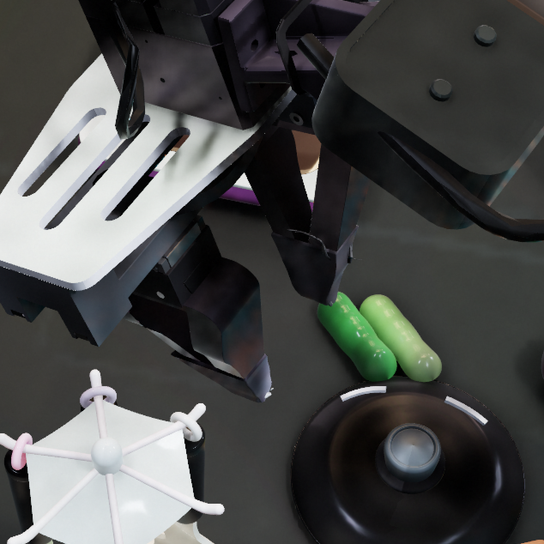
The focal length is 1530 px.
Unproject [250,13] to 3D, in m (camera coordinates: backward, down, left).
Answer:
(-0.367, -0.062, 0.005)

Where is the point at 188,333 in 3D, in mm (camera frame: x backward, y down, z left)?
(-457, 18, 25)

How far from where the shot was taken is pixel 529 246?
0.825 meters

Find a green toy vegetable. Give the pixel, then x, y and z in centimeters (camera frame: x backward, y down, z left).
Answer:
[382, 358], at (-76.0, 4.3, -5.5)

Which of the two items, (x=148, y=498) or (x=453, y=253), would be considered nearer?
(x=148, y=498)

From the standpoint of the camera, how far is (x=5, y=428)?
75.8cm

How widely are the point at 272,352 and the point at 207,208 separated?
3.90 inches

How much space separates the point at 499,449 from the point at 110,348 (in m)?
0.204

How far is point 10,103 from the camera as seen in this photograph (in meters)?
0.881

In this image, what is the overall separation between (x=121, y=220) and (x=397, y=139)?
79mm

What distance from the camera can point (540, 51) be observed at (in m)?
0.353

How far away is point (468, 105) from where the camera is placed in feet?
1.121

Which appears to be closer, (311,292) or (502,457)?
(311,292)

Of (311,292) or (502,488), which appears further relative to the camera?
(502,488)

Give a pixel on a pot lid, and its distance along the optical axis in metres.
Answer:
[392, 512], 0.713 metres

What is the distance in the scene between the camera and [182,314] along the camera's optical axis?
45.5 cm

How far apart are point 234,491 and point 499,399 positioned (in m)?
0.143

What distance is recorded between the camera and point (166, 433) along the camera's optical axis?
21.04 inches

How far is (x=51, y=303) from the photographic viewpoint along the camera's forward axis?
38.6cm
